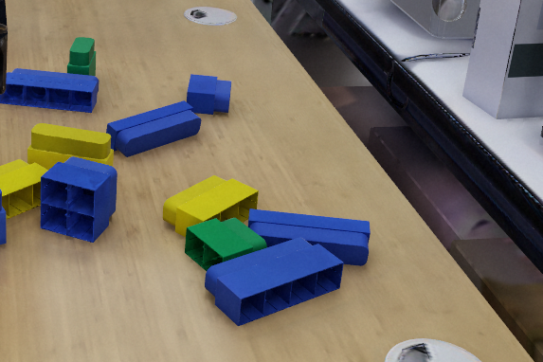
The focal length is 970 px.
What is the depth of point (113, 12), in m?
1.677
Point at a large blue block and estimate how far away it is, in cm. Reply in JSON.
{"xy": [70, 206], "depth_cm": 101.0}
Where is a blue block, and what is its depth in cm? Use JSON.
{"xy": [261, 284], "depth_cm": 90.3}
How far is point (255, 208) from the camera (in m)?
1.077
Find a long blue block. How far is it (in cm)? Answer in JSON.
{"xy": [180, 127], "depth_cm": 122.9}
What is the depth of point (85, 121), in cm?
127.3
